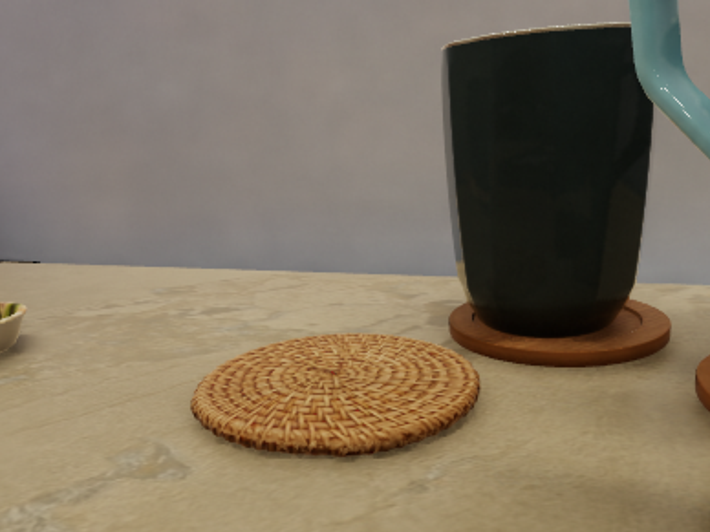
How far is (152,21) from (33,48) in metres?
0.119

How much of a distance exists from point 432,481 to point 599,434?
5.6 cm

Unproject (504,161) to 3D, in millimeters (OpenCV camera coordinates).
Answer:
(54, -37, 248)

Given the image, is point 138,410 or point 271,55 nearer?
point 138,410

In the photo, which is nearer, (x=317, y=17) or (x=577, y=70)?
(x=577, y=70)

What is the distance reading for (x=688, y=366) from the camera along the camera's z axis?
0.247m

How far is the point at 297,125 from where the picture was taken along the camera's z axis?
47.1 centimetres

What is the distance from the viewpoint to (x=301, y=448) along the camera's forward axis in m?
0.194

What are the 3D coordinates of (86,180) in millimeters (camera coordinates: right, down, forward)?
(-218, -69, 555)

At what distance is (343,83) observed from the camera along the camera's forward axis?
0.451 m

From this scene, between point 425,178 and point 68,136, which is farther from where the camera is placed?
point 68,136

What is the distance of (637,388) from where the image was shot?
9.06 inches

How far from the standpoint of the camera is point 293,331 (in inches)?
12.52

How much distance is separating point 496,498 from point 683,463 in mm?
54

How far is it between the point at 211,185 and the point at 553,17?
10.26 inches

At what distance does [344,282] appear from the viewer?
1.348ft

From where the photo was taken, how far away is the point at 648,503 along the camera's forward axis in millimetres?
162

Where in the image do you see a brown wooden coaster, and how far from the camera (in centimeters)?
[624,335], 26.3 centimeters
